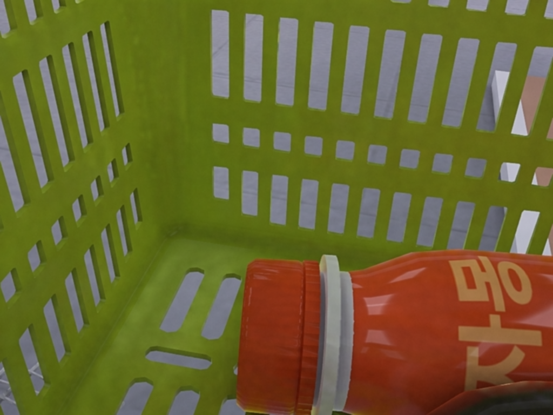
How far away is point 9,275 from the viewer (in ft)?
2.249

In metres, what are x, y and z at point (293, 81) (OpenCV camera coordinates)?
(0.033, -0.246, 1.201)

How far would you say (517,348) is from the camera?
0.438ft

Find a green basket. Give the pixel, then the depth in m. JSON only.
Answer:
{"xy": [171, 205], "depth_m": 0.232}

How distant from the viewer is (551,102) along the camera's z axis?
0.645 feet

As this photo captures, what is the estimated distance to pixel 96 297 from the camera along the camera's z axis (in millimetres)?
661

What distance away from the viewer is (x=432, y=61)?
133.2 centimetres

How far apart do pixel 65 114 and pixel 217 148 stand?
0.233ft

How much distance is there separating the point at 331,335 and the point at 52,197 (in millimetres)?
78

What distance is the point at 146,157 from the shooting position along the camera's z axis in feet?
0.707

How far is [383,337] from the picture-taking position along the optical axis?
0.457ft

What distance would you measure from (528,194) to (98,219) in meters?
0.142

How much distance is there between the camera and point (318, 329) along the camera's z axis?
5.49 inches

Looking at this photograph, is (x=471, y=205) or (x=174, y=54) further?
(x=471, y=205)

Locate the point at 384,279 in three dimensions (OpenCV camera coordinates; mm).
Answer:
(26, 17, 148)

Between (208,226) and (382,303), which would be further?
(208,226)

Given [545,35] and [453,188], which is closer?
[545,35]

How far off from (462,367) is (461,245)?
66.2cm
